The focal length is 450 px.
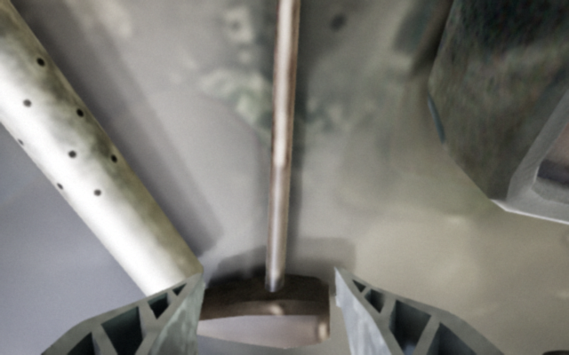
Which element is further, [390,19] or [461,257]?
[461,257]

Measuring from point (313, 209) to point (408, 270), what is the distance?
0.049 m

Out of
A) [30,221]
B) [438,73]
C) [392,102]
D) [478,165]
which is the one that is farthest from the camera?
[30,221]

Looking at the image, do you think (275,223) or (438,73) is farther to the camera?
(275,223)

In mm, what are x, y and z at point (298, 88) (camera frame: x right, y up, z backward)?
(5, 30, -153)

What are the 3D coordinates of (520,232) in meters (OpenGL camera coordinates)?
(0.093, -0.021, -0.177)

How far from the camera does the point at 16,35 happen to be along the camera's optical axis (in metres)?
0.127

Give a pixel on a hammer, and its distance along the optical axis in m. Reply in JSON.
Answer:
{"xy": [299, 298], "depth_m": 0.168}

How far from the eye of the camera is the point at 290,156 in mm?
152

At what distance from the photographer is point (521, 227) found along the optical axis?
0.176 m

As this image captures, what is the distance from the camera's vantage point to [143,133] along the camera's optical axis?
16.1 cm

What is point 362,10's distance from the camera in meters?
0.142

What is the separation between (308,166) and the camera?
166 mm

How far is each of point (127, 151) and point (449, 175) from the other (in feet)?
0.388

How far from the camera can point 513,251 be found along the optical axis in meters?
0.181

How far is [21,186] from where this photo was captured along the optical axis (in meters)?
0.171

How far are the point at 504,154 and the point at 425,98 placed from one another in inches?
2.22

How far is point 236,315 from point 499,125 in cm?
11.4

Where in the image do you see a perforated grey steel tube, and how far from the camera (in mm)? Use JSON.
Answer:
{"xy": [98, 172], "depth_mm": 142}
